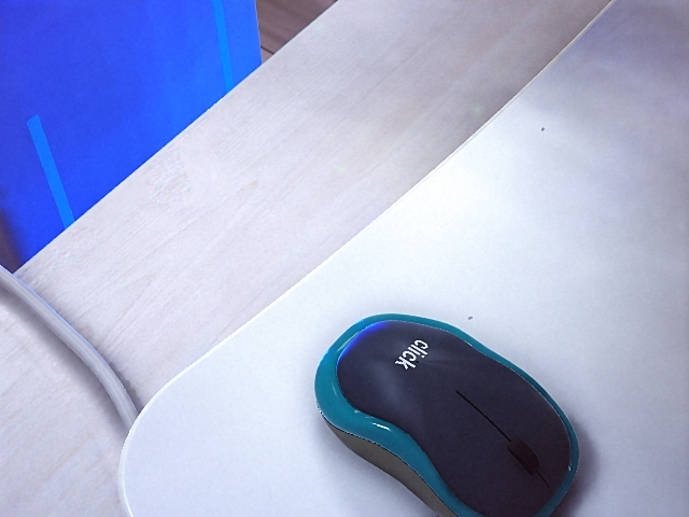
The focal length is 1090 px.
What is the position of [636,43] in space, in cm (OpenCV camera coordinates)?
(14.0, -10.3, 52.3)

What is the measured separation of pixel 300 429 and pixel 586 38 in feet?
0.81

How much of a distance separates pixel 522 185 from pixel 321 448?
0.15m

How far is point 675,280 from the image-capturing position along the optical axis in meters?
0.44

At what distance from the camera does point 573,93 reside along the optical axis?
50.4cm

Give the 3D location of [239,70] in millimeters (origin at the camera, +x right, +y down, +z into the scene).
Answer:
(-111, -199, 1155)

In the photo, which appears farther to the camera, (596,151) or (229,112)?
(229,112)

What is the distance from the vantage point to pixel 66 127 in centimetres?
98.0

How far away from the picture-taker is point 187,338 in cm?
49.3

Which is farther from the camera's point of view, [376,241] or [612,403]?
[376,241]

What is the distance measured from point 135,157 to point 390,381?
0.76 metres

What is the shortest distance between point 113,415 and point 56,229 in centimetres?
60.6

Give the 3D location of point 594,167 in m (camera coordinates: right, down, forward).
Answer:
(0.109, -0.040, 0.476)

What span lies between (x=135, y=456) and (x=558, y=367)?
16.1cm

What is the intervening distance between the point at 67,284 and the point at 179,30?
0.58 metres

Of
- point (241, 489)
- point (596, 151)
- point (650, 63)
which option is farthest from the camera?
point (650, 63)

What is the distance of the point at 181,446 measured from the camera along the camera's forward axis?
15.70 inches

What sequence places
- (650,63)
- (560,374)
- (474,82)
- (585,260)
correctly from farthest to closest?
(474,82) > (650,63) > (585,260) > (560,374)

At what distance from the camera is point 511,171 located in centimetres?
47.6

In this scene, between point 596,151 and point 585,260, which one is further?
point 596,151

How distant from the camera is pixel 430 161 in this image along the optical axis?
55.5 cm

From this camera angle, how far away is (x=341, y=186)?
54.6 centimetres

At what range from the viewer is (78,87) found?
0.97 metres
